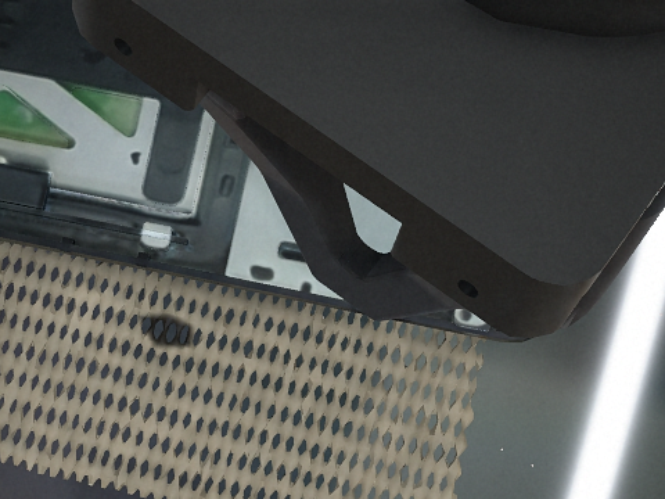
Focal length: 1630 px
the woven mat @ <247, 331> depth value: 387 mm
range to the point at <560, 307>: 164 mm
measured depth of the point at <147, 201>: 389 mm
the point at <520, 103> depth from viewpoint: 168 mm
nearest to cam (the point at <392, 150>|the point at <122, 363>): the point at <392, 150>
